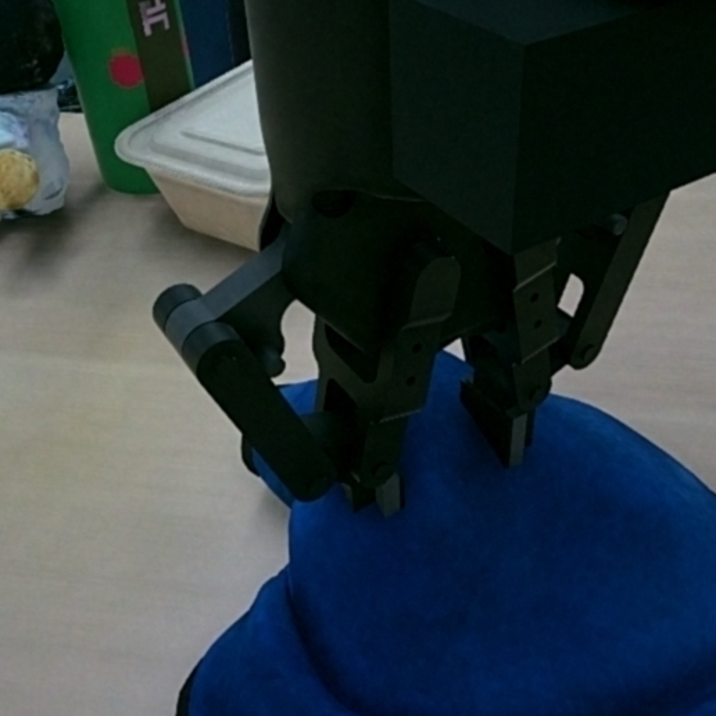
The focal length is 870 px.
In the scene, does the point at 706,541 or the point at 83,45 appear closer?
the point at 706,541

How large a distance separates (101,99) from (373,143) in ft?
1.263

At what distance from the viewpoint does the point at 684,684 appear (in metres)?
0.255

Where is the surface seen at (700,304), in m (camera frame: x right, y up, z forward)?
(0.166, 0.026, 0.425)

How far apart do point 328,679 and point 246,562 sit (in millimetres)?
92

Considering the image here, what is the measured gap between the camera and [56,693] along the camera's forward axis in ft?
0.936

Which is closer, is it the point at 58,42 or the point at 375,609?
the point at 375,609

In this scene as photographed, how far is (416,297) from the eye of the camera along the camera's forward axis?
7.21 inches

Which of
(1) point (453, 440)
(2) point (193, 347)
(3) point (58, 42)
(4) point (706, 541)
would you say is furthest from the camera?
(3) point (58, 42)

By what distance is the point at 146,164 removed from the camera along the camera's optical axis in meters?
0.441

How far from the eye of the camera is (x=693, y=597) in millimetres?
266

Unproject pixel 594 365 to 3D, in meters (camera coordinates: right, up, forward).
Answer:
(0.107, -0.003, 0.394)

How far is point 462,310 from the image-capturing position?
20.6cm

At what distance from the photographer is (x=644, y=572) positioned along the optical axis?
26.7cm

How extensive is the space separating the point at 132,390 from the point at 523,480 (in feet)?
0.675

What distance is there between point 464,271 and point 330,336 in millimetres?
39

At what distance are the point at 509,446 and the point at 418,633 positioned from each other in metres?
0.057

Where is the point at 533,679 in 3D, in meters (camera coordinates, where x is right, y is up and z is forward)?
(0.048, -0.087, 0.240)

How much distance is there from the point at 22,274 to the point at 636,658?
1.190 feet

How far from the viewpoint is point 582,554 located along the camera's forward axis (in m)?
0.263

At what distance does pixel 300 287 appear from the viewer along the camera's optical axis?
179 mm

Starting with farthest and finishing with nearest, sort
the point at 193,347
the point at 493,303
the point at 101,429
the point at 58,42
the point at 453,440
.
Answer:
the point at 58,42
the point at 101,429
the point at 453,440
the point at 493,303
the point at 193,347

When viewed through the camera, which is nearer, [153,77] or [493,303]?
[493,303]
